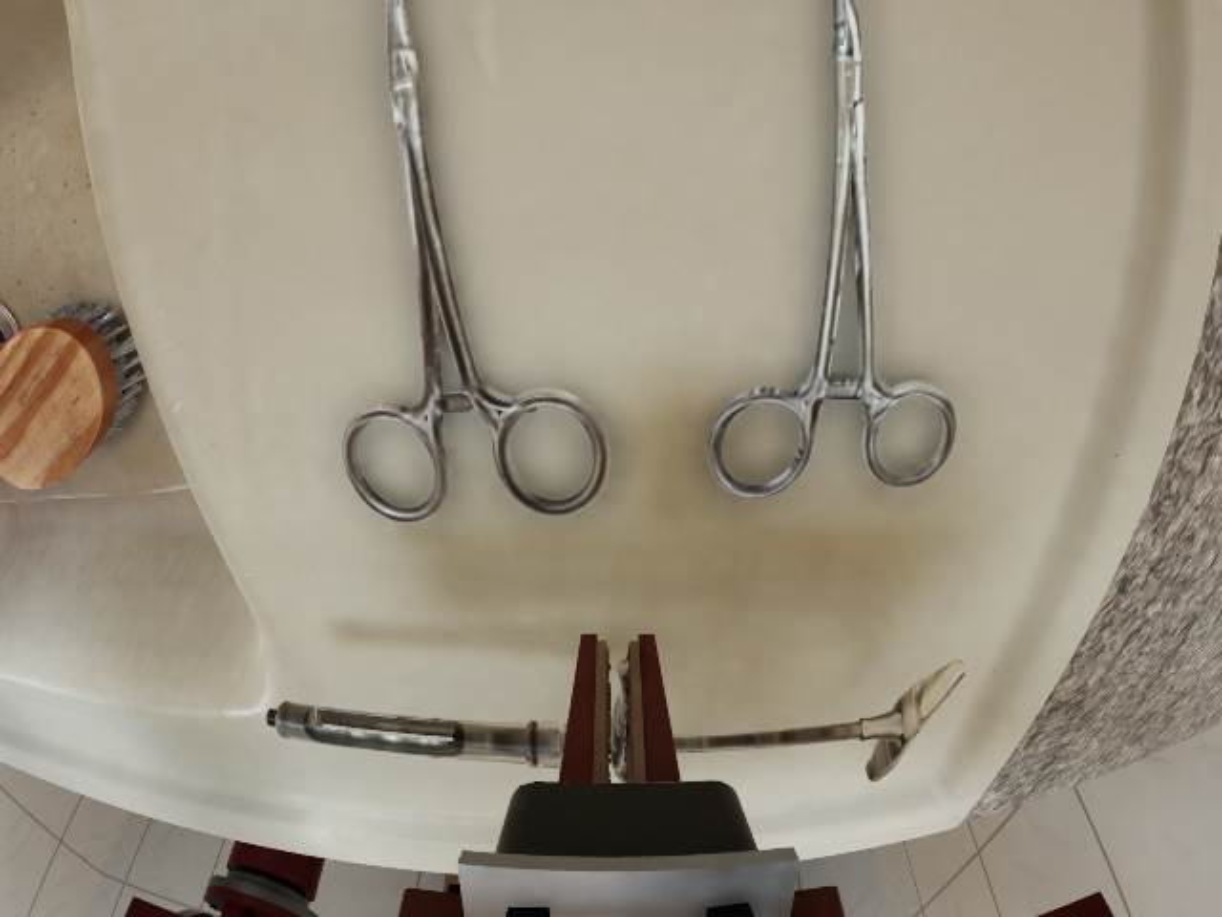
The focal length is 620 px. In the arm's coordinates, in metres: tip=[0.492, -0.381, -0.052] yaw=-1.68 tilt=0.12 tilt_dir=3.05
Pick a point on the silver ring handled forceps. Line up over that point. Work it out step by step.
Silver ring handled forceps: pixel (846, 77)
Going straight down, the gripper lands at: (615, 577)
Offset right in the image: about 0.044 m
Offset up in the image: about 0.125 m
Image right, in the arm's axes = (cos(yaw), sin(yaw)) = (cos(-1.68), sin(-1.68)) = (-0.109, -0.994)
Image up, in the arm's axes = (-sin(yaw), cos(yaw)) = (0.994, -0.109)
Move = offset right * image right + offset up * image up = 0.044 * (-0.109, -0.994) + 0.125 * (0.994, -0.109) = (0.119, -0.057) m
New position = tip + move = (0.492, -0.381) + (0.119, -0.057) = (0.611, -0.438) m
Length of the move = sqrt(0.119^2 + (-0.057)^2) = 0.132 m
Lined up already (within 0.02 m)? 0.132 >= 0.02, so no
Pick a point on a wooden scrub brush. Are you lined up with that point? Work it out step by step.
Wooden scrub brush: pixel (42, 365)
Going straight down, the gripper lands at: (615, 577)
Offset right in the image: about -0.252 m
Offset up in the image: about 0.050 m
Image right, in the arm's axes = (cos(yaw), sin(yaw)) = (cos(-1.68), sin(-1.68)) = (-0.109, -0.994)
Image up, in the arm's axes = (-sin(yaw), cos(yaw)) = (0.994, -0.109)
Move = offset right * image right + offset up * image up = -0.252 * (-0.109, -0.994) + 0.050 * (0.994, -0.109) = (0.077, 0.245) m
New position = tip + move = (0.492, -0.381) + (0.077, 0.245) = (0.569, -0.136) m
Length of the move = sqrt(0.077^2 + 0.245^2) = 0.257 m
Lined up (within 0.02 m)? 0.257 >= 0.02, so no
